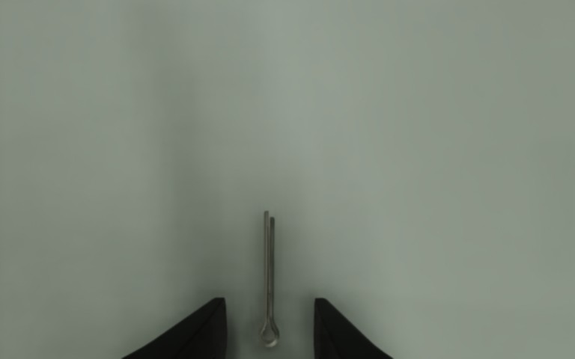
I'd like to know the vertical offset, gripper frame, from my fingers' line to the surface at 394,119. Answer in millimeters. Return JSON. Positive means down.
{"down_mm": -49}
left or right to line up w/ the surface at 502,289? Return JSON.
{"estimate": "right"}
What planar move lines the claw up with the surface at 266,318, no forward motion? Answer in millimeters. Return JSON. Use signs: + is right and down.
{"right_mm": -2, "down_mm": 5}
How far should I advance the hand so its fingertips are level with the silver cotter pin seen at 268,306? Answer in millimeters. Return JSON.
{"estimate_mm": 9}
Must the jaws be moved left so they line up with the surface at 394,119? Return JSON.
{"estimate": false}
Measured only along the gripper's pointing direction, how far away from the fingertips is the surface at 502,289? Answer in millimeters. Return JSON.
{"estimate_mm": 12}
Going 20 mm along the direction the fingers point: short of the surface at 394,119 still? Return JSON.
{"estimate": true}
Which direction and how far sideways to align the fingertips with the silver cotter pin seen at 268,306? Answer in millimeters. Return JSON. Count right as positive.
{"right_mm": -1}
